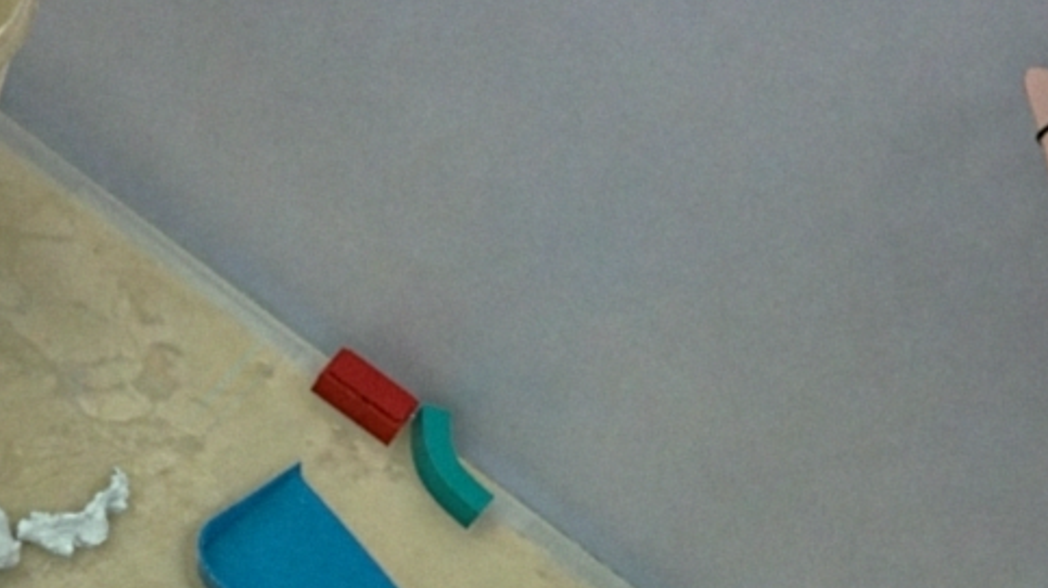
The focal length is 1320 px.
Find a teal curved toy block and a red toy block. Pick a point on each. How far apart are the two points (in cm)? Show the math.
Teal curved toy block: pixel (448, 491), depth: about 83.2 cm
Red toy block: pixel (341, 374), depth: about 83.8 cm
Offset in the image plane: about 10.0 cm
Depth offset = 83.8 - 83.2 = 0.6 cm
Straight-line distance = sqrt(offset in the image plane^2 + depth offset^2) = sqrt(10.0^2 + 0.6^2) = 10.0 cm
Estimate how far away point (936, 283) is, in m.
0.670
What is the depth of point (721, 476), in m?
0.805
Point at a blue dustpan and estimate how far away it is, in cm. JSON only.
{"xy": [252, 573], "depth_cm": 75.4}
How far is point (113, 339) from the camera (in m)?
0.809
